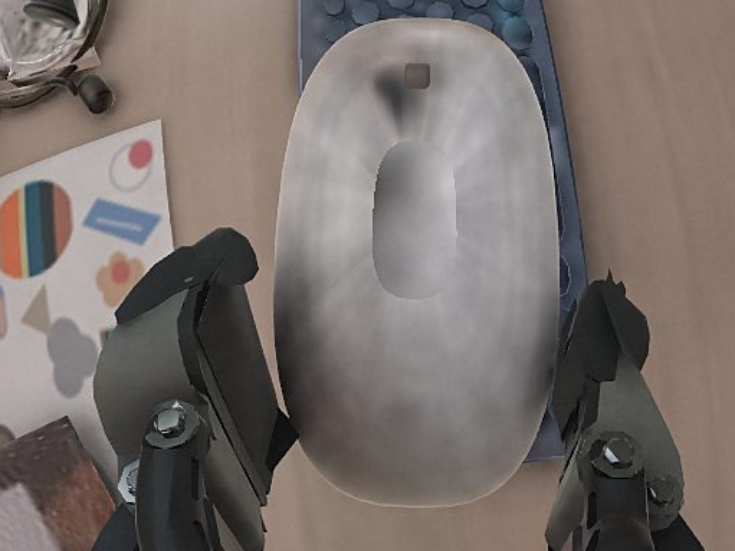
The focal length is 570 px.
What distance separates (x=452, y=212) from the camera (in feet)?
0.37

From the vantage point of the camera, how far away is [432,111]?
0.393 feet

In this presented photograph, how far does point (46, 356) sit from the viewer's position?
27.7 centimetres

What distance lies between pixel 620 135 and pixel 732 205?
0.07 metres

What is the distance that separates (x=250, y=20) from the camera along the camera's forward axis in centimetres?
29.3

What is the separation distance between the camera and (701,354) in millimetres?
246

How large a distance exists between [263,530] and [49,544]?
21.9cm

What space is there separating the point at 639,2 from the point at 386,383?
0.930 feet

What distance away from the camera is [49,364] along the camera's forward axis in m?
0.28

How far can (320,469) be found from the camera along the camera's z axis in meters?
0.13

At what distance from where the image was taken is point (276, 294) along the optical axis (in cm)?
12.4

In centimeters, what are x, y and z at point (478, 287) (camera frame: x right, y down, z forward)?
(2.2, 0.2, 11.1)

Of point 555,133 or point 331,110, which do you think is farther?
point 555,133

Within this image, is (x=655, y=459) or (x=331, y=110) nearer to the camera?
(x=655, y=459)

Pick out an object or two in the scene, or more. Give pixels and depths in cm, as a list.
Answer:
- white computer mouse (414, 200): 11.4 cm

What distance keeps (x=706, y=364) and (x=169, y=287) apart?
25.6cm

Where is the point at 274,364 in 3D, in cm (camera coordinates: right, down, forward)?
(-4.5, 4.2, 26.6)
